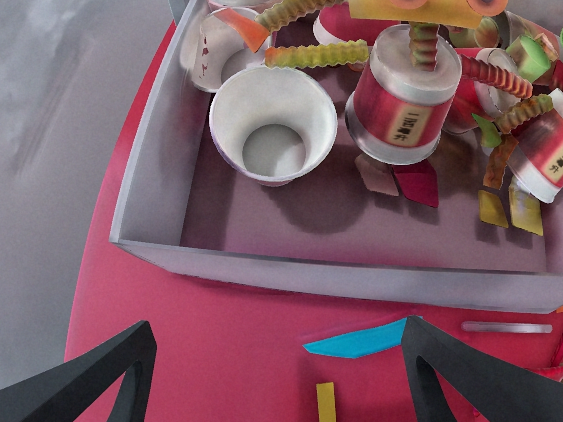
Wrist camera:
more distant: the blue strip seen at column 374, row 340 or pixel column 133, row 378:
The blue strip seen at column 374, row 340
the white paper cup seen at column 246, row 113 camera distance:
23cm
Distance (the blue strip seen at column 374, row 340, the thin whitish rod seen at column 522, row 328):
14cm
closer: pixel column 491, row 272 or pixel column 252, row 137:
Pixel column 491, row 272
